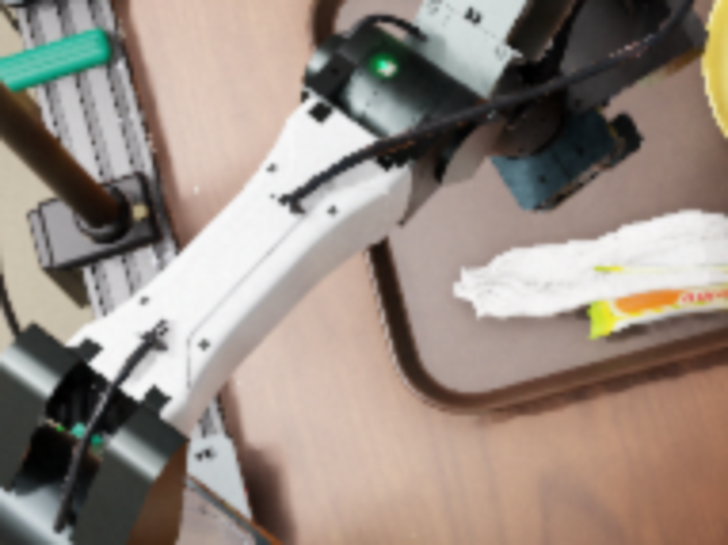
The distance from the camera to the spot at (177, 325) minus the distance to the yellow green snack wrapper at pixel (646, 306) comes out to -44 cm.
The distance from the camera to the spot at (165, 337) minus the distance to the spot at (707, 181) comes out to -46 cm.
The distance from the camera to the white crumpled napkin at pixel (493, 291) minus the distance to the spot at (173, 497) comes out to 44 cm.
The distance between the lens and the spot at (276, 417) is 178 cm.
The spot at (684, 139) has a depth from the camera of 179 cm.
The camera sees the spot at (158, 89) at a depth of 184 cm.
